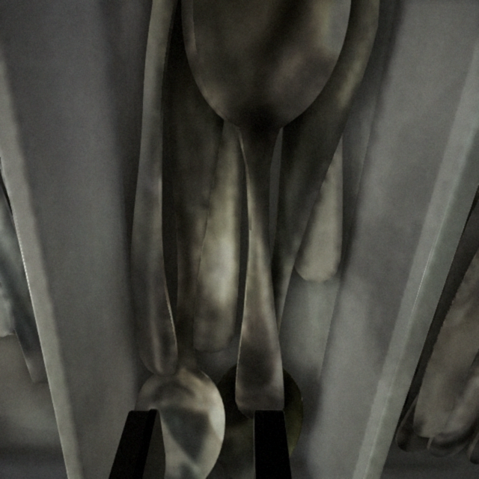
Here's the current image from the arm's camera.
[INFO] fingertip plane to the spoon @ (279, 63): 2.8 centimeters
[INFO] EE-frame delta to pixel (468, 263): right: 8.8 centimeters, up: 2.0 centimeters and forward: 5.2 centimeters
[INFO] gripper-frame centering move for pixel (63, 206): left: 3.4 centimeters and up: 5.3 centimeters
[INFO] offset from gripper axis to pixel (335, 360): right: 4.3 centimeters and down: 1.5 centimeters
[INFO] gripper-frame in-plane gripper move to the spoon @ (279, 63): right: 1.6 centimeters and up: 8.4 centimeters
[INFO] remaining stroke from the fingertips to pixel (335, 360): 4.3 centimeters
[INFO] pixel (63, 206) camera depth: 8.9 centimeters
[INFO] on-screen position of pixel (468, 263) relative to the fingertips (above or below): above
